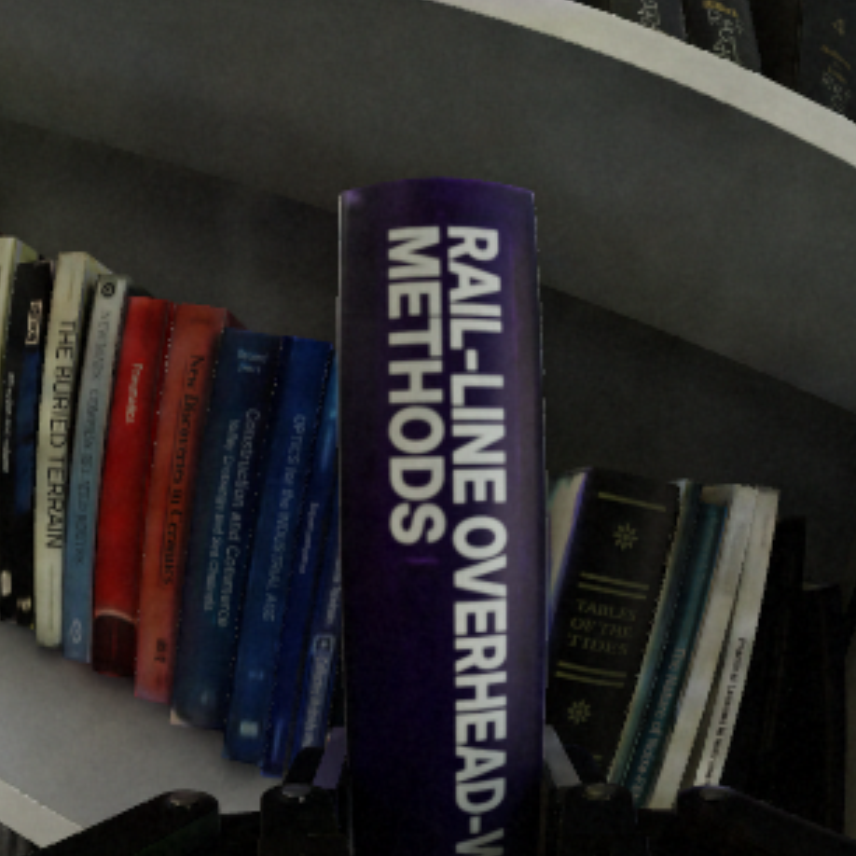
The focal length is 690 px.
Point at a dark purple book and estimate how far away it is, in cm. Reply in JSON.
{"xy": [448, 683], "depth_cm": 11.2}
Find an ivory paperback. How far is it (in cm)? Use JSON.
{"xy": [65, 365], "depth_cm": 37.6}
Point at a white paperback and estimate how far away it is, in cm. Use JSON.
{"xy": [717, 737], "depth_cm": 34.6}
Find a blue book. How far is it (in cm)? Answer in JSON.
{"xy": [264, 622], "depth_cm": 34.0}
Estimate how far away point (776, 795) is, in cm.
39.4
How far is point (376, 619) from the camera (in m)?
0.115
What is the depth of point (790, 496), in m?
0.525
